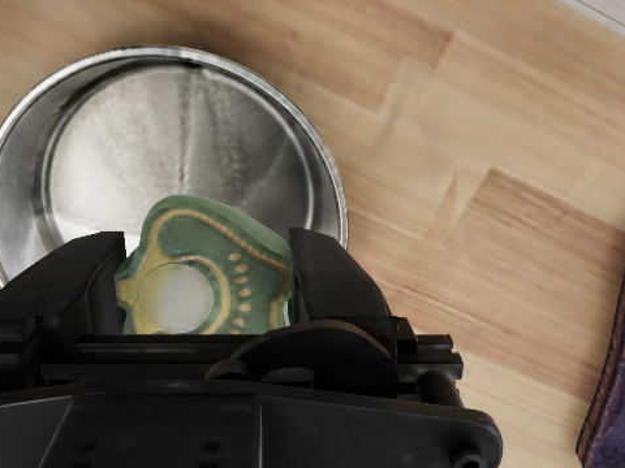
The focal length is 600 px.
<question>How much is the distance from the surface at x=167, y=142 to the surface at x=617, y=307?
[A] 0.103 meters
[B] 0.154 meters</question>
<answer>[B] 0.154 meters</answer>
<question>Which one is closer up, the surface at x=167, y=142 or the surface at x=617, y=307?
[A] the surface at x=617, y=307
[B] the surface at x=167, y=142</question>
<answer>[B] the surface at x=167, y=142</answer>
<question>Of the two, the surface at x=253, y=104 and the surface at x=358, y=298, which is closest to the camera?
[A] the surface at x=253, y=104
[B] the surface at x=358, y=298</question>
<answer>[B] the surface at x=358, y=298</answer>
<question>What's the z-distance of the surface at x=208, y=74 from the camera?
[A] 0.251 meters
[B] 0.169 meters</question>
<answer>[B] 0.169 meters</answer>
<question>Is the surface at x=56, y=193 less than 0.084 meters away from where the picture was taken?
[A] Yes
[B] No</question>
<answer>[B] No</answer>
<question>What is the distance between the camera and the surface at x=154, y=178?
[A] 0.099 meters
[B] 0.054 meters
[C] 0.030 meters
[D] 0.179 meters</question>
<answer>[D] 0.179 meters</answer>
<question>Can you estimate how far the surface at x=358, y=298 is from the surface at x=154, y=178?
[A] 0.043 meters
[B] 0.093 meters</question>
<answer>[B] 0.093 meters</answer>
